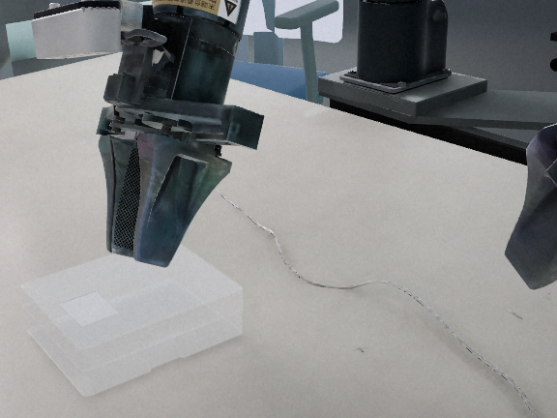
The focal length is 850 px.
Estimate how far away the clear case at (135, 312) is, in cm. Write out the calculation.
Real size ≈ 12.2 cm
Edges: (38, 345), (232, 280)
Apparent size = √((232 − 38)² + (345 − 280)²) = 205 px
Distance = focal length × real size / apparent size = 850 × 12.2 / 205 = 50.6 cm
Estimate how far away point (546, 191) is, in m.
0.33
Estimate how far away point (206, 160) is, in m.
0.48
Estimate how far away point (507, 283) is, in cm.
56.6
